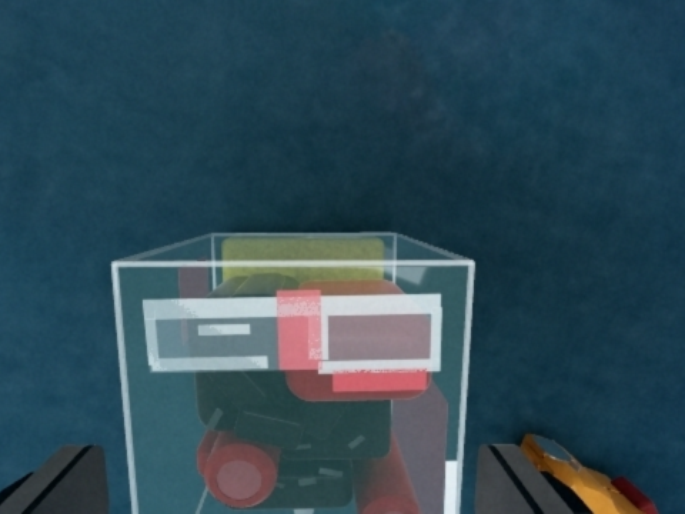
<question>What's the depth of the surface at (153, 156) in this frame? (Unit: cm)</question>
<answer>It's 16.6 centimeters away.</answer>
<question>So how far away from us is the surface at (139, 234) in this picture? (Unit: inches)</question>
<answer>The camera is 6.7 inches from the surface at (139, 234).</answer>
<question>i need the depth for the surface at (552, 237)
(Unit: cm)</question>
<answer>The surface at (552, 237) sits about 18.6 centimeters away.</answer>
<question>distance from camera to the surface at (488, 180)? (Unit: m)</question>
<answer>Around 0.180 meters.</answer>
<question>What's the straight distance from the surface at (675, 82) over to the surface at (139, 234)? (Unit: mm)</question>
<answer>Around 261 millimeters.</answer>
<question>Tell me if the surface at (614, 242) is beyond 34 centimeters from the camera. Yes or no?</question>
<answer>No</answer>
